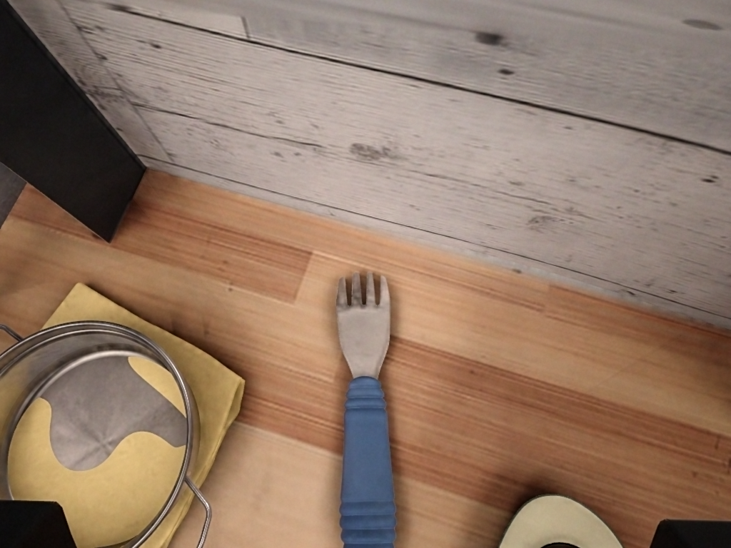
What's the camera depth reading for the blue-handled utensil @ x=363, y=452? 8.5 in
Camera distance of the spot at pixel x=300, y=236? 10.2 in
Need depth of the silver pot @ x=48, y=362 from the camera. 8.8 in
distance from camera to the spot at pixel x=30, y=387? 8.9 in
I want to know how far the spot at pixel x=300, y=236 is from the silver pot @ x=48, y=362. 5.1 in
